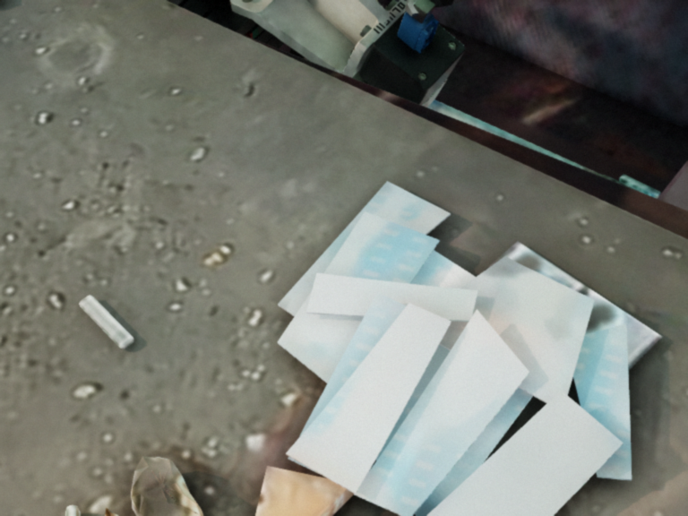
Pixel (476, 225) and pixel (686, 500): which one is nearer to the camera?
pixel (686, 500)
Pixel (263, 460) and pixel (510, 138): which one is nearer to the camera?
pixel (263, 460)
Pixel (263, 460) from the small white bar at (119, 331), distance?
about 55 mm
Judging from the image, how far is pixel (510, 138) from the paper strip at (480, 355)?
about 347 mm
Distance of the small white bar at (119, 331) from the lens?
about 355 mm
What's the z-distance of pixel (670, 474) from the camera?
about 317 mm
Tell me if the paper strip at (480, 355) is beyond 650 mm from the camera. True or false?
false
